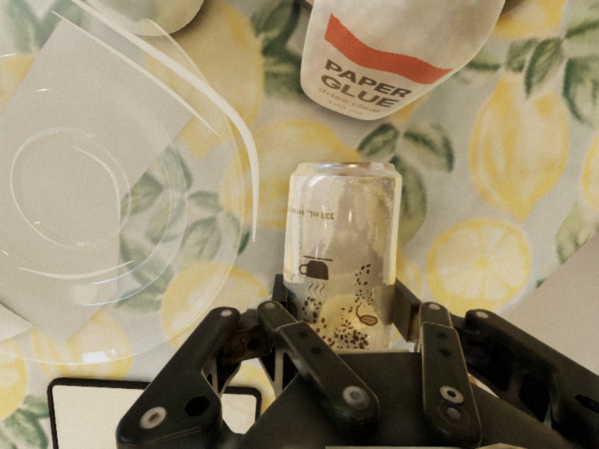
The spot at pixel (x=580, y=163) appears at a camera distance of 6.7 in.
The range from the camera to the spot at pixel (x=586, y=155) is 6.6 in.
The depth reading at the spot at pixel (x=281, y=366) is 3.6 in.
